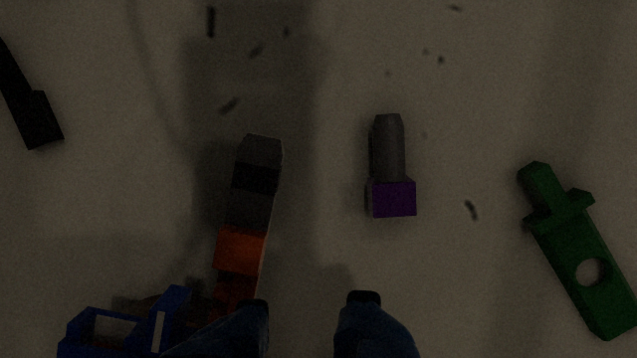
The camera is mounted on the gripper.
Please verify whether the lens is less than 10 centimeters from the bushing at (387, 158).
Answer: no
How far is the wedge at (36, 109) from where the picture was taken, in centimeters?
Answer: It's 19.5 centimeters away.
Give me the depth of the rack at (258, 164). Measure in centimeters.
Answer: Depth: 16.3 centimeters.
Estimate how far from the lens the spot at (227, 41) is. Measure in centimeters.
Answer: About 19.6 centimeters from the camera.
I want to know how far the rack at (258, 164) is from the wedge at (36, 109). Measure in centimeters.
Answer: About 11.8 centimeters apart.
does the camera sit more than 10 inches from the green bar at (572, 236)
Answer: no
